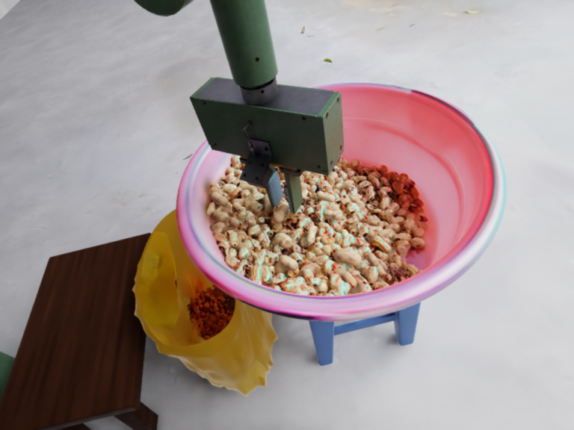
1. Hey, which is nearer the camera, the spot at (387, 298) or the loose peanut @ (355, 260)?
The spot at (387, 298).
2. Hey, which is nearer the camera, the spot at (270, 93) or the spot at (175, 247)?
The spot at (270, 93).
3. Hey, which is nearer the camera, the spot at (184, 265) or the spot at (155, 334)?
The spot at (155, 334).
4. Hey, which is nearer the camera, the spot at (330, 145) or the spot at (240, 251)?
The spot at (330, 145).
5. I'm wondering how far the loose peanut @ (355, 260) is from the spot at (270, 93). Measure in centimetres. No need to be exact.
Around 22 centimeters.
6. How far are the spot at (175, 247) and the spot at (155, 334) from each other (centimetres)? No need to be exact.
Around 24 centimeters.
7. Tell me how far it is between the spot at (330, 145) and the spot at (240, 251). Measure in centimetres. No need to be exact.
Around 17 centimeters.
